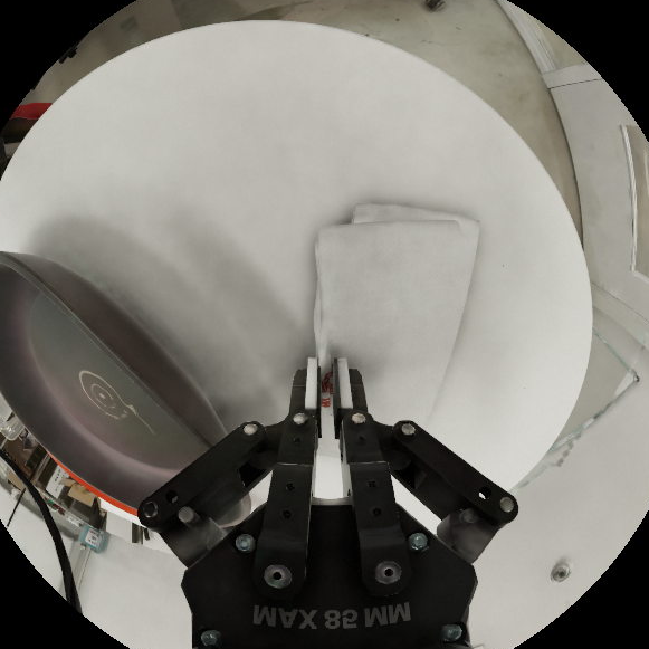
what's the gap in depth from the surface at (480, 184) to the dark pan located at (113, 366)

~5.1 centimetres

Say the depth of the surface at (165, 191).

~9.8 centimetres

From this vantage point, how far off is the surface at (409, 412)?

~15.7 centimetres

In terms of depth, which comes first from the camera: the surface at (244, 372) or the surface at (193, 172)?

the surface at (193, 172)

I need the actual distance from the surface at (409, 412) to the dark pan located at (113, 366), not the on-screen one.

~21.8 centimetres

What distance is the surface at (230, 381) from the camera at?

~15.7 centimetres

